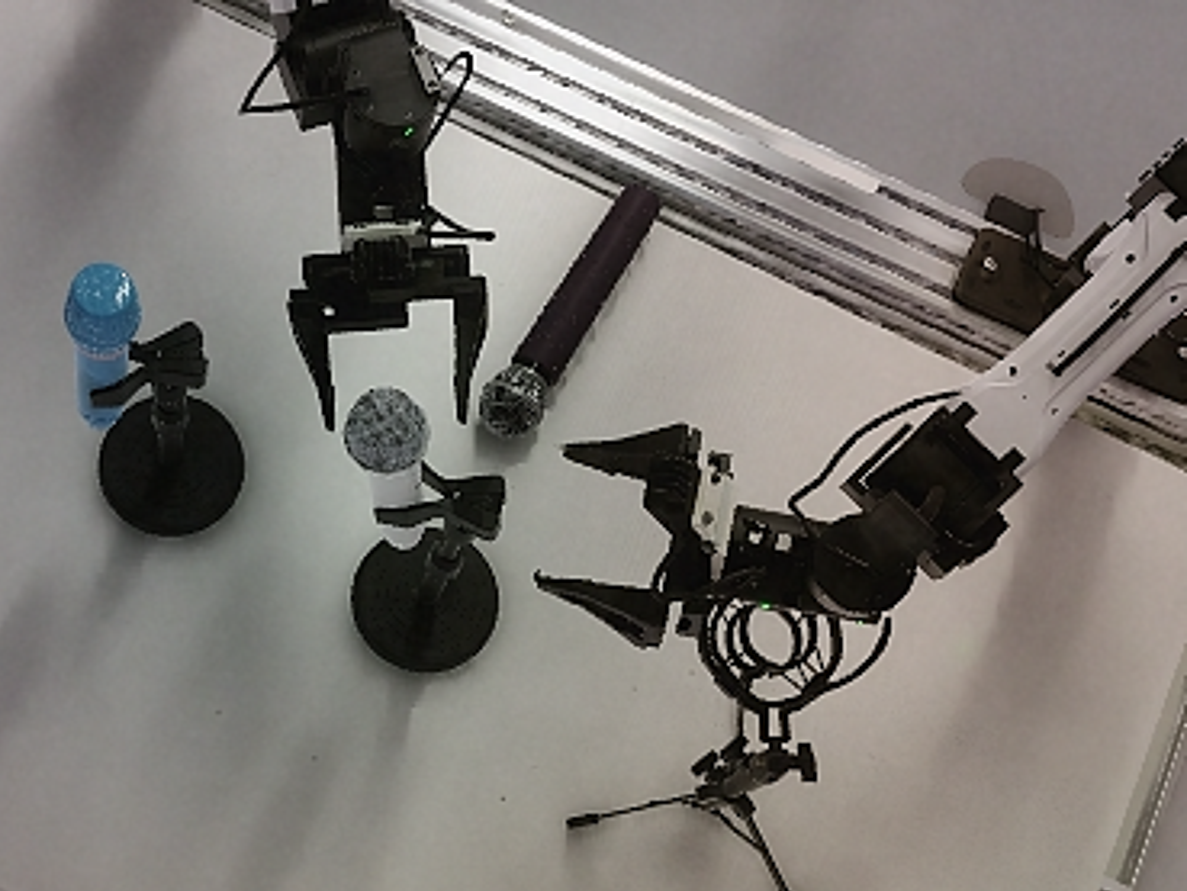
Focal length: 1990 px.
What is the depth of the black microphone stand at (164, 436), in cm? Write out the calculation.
True size ≈ 10.3 cm
Edge pixels: (97, 461), (224, 415)
Size in the image = √((224 - 97)² + (461 - 415)²) = 135 px
Distance from the camera = focal length × true size / size in the image = 1990 × 10.3 / 135 = 151.8 cm
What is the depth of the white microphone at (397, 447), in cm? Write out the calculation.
True size ≈ 4.8 cm
Edge pixels: (344, 447), (427, 447)
Size in the image = 427 - 344 = 83 px
Distance from the camera = focal length × true size / size in the image = 1990 × 4.8 / 83 = 115.1 cm
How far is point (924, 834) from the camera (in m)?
1.483
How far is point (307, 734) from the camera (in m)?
1.466
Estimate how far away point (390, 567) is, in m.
1.491
